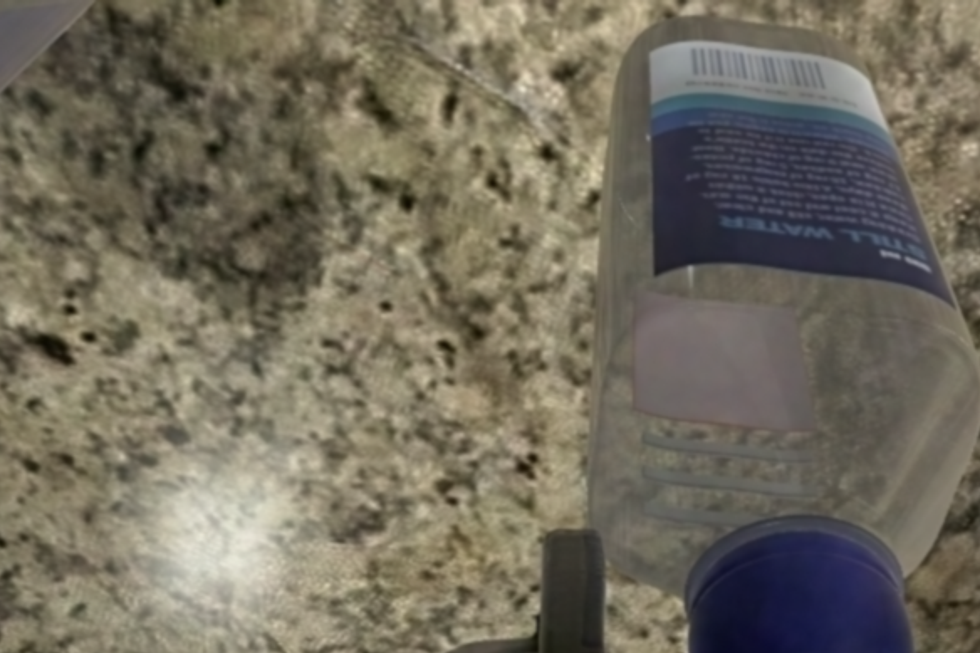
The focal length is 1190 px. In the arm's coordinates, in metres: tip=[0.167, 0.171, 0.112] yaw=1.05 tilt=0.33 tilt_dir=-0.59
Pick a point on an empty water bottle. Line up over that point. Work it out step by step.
Empty water bottle: at (712, 397)
Where the gripper would land: (745, 131)
Offset right in the picture: about -0.015 m
Offset up in the picture: about 0.018 m (measured parallel to the ground, though from here the point appears below the landing spot)
Picture right, in the arm's axes = (cos(yaw), sin(yaw)) = (cos(1.05), sin(1.05)) = (0.498, 0.867)
Picture up, in the arm's axes = (-sin(yaw), cos(yaw)) = (-0.867, 0.498)
Move = offset right * picture right + offset up * picture up = -0.015 * (0.498, 0.867) + 0.018 * (-0.867, 0.498) = (-0.023, -0.004) m
New position = tip + move = (0.167, 0.171) + (-0.023, -0.004) = (0.144, 0.167) m
Length of the move = sqrt((-0.023)^2 + (-0.004)^2) = 0.023 m
Lined up to begin with (within 0.02 m)? 0.023 >= 0.02, so no
